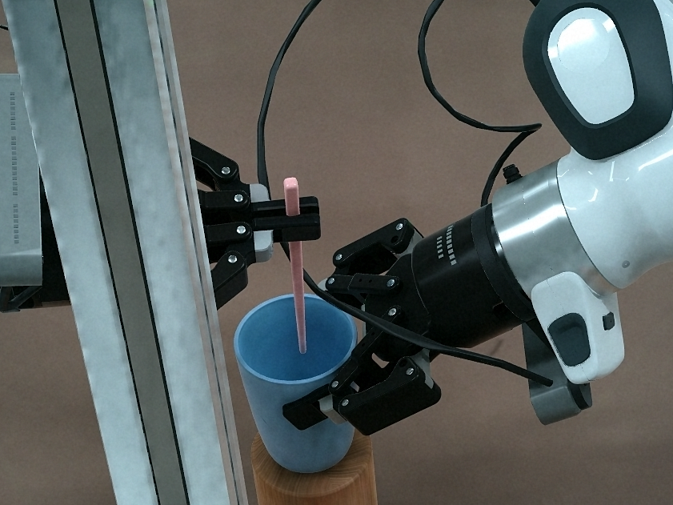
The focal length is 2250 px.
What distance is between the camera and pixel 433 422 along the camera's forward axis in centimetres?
167.7

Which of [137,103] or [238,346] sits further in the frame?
[238,346]

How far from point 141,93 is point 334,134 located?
1274 mm

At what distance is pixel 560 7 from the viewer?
132.6cm

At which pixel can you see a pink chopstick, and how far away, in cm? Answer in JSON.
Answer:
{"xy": [295, 266], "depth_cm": 132.1}

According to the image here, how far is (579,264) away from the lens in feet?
4.366

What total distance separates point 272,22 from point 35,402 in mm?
474

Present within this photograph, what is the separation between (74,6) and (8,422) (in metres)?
1.121

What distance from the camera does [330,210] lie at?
184.7 centimetres

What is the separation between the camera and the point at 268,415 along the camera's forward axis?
1.437 m

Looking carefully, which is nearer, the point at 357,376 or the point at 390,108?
the point at 357,376

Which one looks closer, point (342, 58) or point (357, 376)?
point (357, 376)

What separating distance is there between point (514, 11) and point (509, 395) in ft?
1.497

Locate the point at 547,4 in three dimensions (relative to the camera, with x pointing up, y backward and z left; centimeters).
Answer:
(14.8, -133.7, -12.6)

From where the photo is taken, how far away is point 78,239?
682 mm

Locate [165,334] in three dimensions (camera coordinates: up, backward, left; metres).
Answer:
(-0.026, -0.712, 0.054)

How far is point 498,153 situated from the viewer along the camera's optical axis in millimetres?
1881

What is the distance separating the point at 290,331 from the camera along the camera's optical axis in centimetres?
147.7
